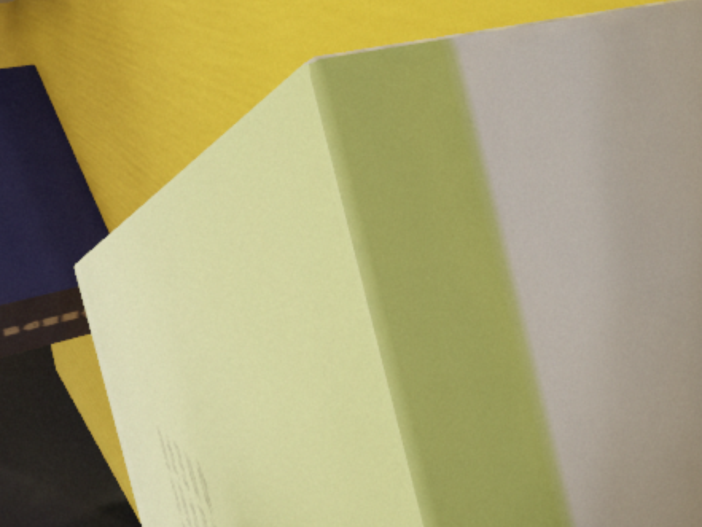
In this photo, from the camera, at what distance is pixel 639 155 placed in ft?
0.20

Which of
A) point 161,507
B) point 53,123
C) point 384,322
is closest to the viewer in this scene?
point 384,322

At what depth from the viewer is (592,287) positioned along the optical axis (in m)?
0.06

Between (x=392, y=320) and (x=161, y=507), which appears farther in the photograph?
(x=161, y=507)

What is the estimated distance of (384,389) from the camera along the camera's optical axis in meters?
0.06

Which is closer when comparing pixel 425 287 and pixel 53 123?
pixel 425 287

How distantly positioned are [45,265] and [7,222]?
31 millimetres

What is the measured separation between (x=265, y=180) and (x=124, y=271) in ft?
0.35

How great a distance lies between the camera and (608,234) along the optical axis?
0.194 feet

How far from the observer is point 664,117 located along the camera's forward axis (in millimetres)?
61

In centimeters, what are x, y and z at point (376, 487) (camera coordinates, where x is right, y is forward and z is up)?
(0.2, 6.0, -1.4)

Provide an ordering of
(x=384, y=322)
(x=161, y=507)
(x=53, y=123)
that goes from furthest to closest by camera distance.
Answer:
(x=53, y=123), (x=161, y=507), (x=384, y=322)

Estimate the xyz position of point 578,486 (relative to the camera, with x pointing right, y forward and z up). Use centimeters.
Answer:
(1.4, 5.8, -1.4)

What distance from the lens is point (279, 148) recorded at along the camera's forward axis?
0.203ft

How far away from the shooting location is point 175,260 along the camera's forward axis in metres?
0.11

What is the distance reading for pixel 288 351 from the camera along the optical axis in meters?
0.07

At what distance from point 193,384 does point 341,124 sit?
0.08m

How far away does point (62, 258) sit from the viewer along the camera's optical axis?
43.1 centimetres

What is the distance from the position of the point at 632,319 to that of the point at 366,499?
0.02 meters

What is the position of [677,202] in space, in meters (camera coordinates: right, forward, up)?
(0.021, 0.061, 0.004)

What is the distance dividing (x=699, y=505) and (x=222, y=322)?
0.05 meters
